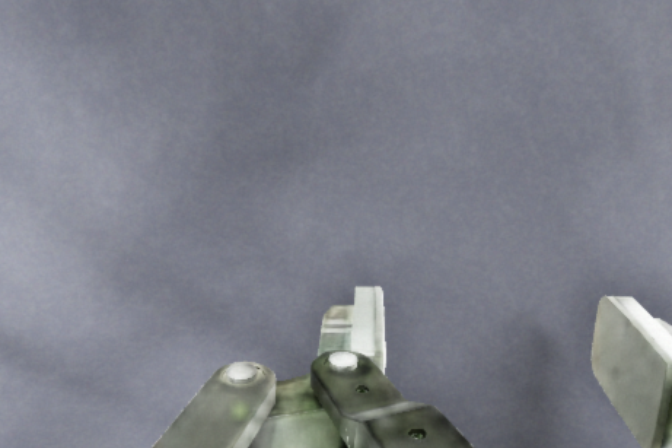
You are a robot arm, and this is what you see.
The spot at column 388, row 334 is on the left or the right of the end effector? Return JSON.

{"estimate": "left"}

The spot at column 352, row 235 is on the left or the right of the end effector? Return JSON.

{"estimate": "left"}

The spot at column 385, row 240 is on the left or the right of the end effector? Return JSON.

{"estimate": "left"}

